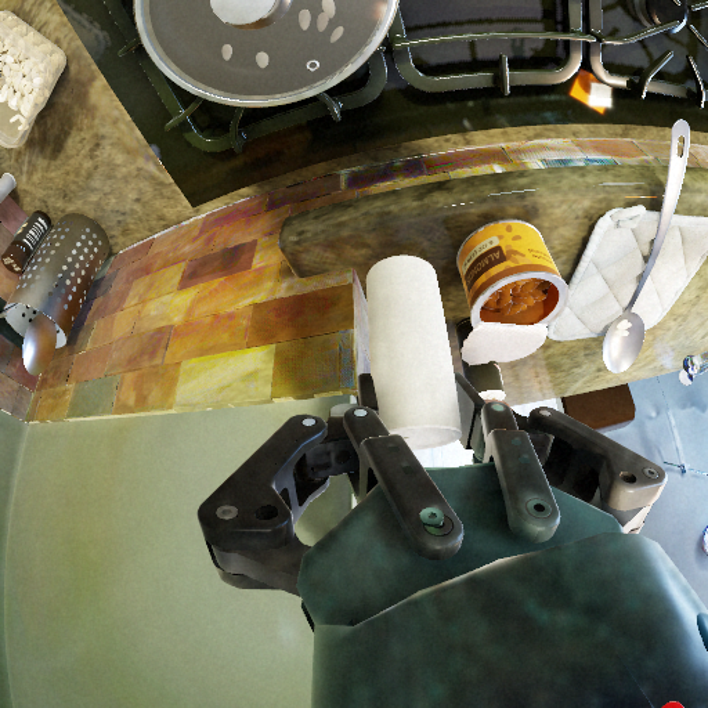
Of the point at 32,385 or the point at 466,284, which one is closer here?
the point at 466,284

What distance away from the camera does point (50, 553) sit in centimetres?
24.9

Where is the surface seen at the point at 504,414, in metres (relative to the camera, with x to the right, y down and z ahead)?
(0.054, 0.022, 0.119)

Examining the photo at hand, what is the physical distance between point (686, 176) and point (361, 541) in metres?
0.402

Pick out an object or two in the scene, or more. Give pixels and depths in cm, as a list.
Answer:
- white quilted pot holder (603, 255): 26.1 cm
- stove grate (185, 123): 29.1 cm
- orange can (490, 335): 28.0 cm
- metal spoon (36, 340): 30.5 cm
- perforated steel utensil holder (90, 238): 40.5 cm

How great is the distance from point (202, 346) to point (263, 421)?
0.342ft

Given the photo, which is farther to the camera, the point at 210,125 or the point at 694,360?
the point at 694,360

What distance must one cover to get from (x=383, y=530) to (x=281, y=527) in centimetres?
2.3

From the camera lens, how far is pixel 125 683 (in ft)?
0.542

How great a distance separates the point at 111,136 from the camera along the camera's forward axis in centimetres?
30.9

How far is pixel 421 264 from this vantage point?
174mm

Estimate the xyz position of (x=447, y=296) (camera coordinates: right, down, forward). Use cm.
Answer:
(9.4, -5.8, 34.4)

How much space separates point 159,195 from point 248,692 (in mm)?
548

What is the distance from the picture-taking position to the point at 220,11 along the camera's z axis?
0.133 meters

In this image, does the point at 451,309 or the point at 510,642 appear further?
the point at 451,309

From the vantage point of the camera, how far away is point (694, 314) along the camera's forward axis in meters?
0.359

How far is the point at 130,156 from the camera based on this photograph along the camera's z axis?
341 mm

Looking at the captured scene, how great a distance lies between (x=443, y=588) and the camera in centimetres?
3.8
